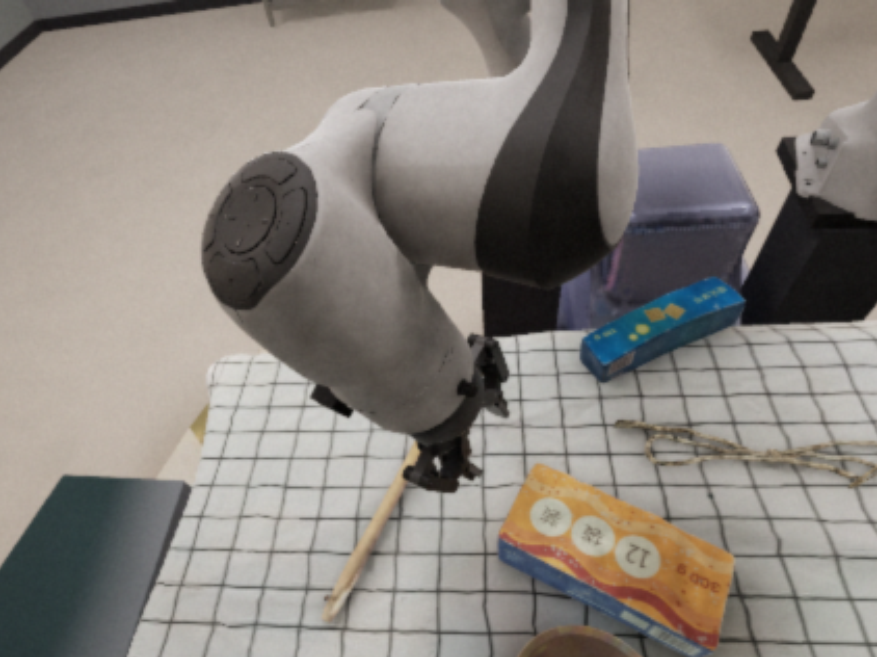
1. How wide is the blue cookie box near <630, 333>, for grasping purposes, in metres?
About 0.067 m across.
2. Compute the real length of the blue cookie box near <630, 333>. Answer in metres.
close to 0.212 m
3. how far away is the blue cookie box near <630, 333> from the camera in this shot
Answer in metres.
Approximately 0.642 m.
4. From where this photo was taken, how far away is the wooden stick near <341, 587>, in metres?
The wooden stick near <341, 587> sits about 0.543 m away.
